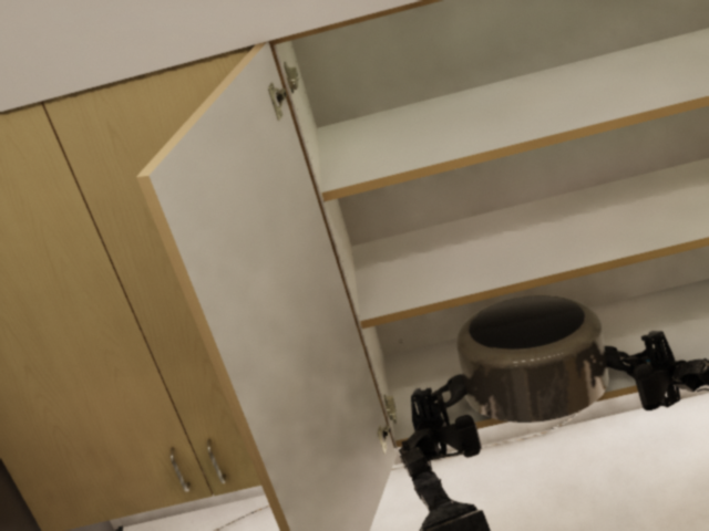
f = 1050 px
dist the cabinet door at (280, 248) to the pot at (541, 376) (metres)? Roughly is fine. Leave out the unit.

0.6

dist point (259, 458) to point (431, 96) (metres)? Roughly is fine. Leave out the unit.

0.9

dist point (188, 378) to point (485, 526) (metres)? Roughly is fine. Leave out the unit.

0.7

dist point (417, 75) to point (346, 247) (metres)? Roughly is fine. Leave out the unit.

0.4

Estimate how far from the lens the cabinet door at (280, 248) is. Report lengths in metres. Roughly is fine. Leave out the unit.

1.7

Estimate the camera's range to the pot at (541, 376). Report lengths in metres. Roughly is fine. Leave out the unit.

2.0

Of point (188, 378) and point (259, 458), which one is farther from the camera?

point (188, 378)

